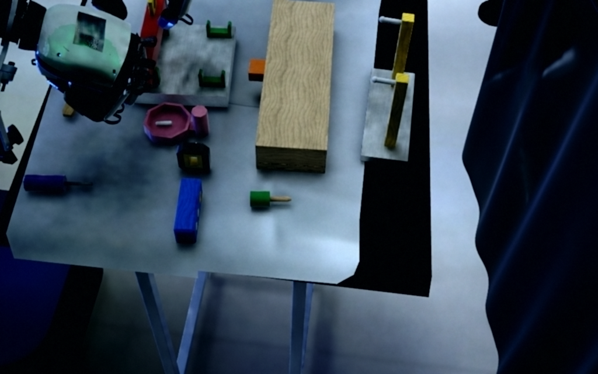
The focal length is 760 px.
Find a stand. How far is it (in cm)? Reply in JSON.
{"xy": [397, 108], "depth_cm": 87.7}
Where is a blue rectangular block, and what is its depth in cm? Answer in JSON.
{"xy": [193, 192], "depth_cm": 87.0}
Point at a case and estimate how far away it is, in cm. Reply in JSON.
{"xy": [291, 122], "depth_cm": 91.0}
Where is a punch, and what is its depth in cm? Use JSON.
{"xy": [34, 183], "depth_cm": 88.5}
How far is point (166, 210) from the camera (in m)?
0.889
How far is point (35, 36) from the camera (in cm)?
76.7
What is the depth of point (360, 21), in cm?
108.6
